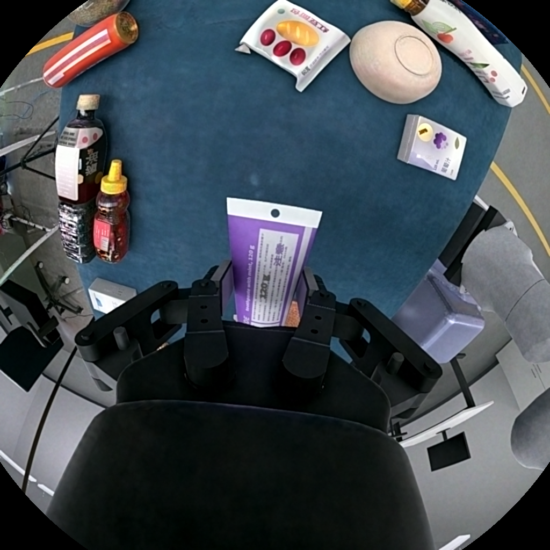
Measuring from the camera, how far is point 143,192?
286mm

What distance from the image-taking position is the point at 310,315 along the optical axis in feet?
0.273

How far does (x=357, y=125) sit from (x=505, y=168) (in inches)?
56.90

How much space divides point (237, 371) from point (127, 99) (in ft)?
1.152

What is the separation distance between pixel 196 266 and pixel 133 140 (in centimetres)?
22.6

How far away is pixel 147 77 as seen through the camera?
7.19 inches

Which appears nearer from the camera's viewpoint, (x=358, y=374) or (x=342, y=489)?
(x=342, y=489)

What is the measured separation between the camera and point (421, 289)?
544 millimetres

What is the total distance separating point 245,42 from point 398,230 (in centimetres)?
33.3

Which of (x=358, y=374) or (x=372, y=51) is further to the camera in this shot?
(x=372, y=51)

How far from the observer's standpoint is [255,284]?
0.457ft

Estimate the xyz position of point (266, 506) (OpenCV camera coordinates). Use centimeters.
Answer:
(-0.1, 2.1, 1.3)

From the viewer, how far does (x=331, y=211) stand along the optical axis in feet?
1.005

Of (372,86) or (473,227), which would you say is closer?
(372,86)

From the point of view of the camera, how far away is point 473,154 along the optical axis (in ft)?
0.735

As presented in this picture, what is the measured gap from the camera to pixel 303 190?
0.949 ft

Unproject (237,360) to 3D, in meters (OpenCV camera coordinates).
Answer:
(-0.012, 0.026, 0.066)
